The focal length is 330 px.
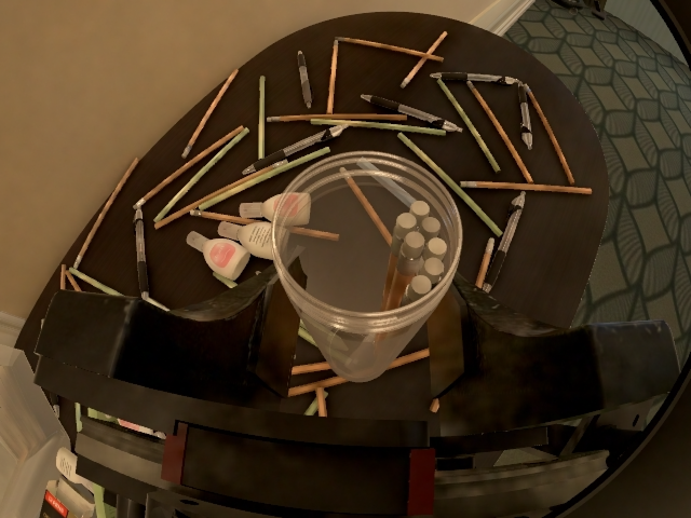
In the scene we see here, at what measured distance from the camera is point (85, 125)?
0.322 metres

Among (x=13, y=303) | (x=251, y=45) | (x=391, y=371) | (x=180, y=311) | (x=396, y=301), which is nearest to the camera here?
(x=180, y=311)

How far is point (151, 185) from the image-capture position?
403mm

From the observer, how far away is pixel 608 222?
110.1 centimetres

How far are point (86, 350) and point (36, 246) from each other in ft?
1.673

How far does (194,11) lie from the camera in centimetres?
34.8

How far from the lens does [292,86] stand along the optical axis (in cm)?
44.5

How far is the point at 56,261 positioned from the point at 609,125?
2187mm

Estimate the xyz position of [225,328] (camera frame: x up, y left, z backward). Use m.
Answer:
(-0.016, 0.027, -0.071)

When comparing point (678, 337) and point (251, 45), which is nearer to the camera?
point (251, 45)

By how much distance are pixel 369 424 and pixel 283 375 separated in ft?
0.306

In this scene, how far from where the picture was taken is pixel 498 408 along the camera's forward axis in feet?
0.214

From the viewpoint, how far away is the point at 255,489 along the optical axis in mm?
29

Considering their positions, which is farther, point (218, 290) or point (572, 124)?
point (572, 124)

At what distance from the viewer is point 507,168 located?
1.205ft

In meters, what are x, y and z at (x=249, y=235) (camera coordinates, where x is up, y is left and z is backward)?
(0.024, 0.099, -0.337)

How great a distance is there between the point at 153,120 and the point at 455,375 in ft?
1.691

